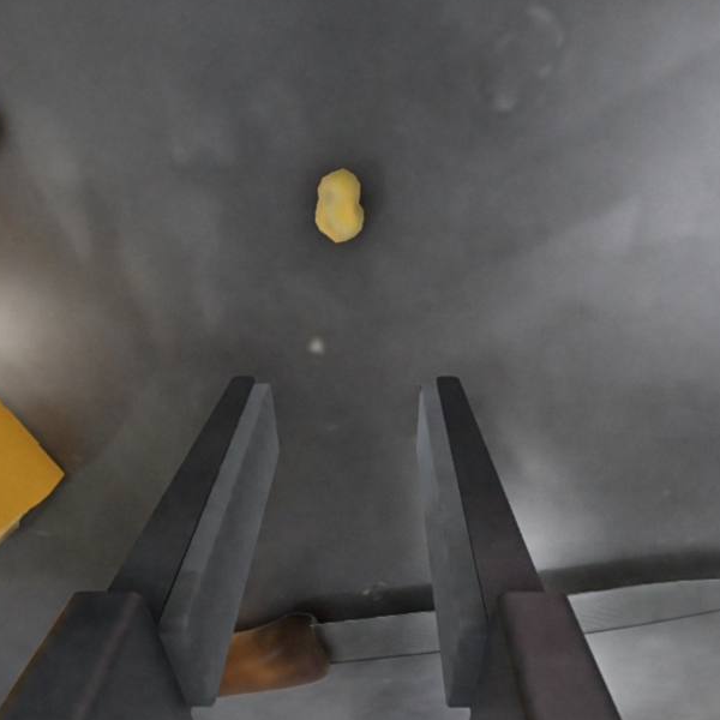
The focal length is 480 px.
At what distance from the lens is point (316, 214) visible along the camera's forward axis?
109 mm

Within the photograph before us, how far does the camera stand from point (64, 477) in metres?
0.160

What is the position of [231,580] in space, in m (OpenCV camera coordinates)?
(-0.018, 0.030, 0.066)

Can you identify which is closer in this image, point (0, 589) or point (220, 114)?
point (220, 114)

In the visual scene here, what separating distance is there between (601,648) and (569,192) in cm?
20.7

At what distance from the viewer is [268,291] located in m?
0.122

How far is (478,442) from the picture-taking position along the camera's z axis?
0.074 m

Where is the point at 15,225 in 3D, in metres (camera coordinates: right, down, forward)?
(-0.081, -0.032, 0.115)

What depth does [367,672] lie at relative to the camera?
0.740 feet

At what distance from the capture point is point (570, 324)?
4.90 inches

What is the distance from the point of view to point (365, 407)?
14.1 centimetres

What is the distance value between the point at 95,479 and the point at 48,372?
0.140 ft

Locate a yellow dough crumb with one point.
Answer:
(345, 192)

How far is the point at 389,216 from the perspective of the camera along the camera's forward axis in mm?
111

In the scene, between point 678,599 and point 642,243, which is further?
point 678,599

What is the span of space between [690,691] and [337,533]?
0.688ft

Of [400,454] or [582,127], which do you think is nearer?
[582,127]

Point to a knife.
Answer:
(265, 663)

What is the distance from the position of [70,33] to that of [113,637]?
0.108 meters
